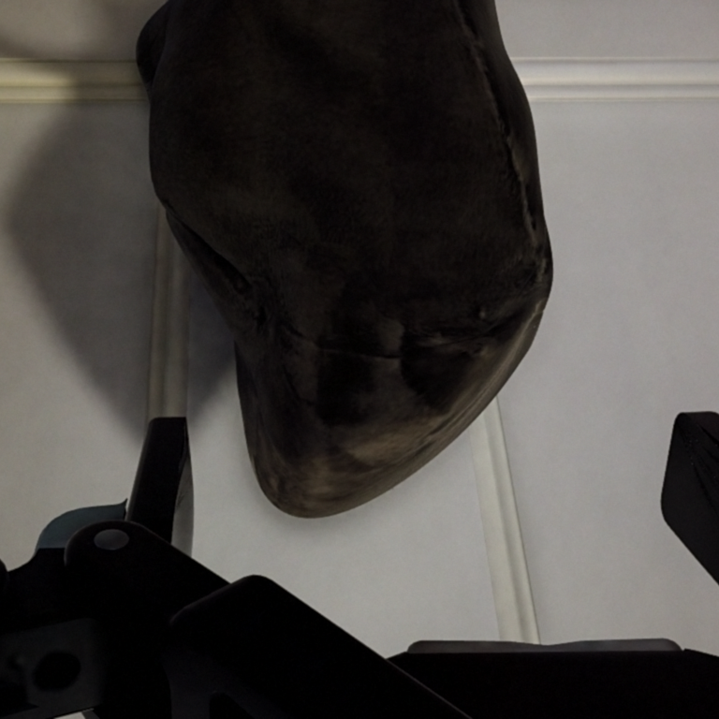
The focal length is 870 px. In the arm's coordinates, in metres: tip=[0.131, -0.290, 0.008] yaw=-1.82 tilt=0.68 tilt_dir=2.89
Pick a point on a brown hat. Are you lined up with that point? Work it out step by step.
Brown hat: pixel (281, 166)
Going straight down, the gripper lands at: (379, 122)
Error right in the image: about -0.024 m
Error up in the image: about -0.004 m
Image right, in the arm's axes = (cos(yaw), sin(yaw)) = (cos(-1.82), sin(-1.82)) = (-0.247, -0.969)
Image up, in the arm's axes = (-sin(yaw), cos(yaw)) = (0.969, -0.247)
Move = error right * image right + error up * image up = -0.024 * (-0.247, -0.969) + (-0.004) * (0.969, -0.247) = (0.002, 0.024) m
Goal = tip + move = (0.131, -0.290) + (0.002, 0.024) = (0.133, -0.266) m
Distance to move = sqrt(0.002^2 + 0.024^2) = 0.024 m
Lined up (within 0.02 m)? 0.024 >= 0.02, so no
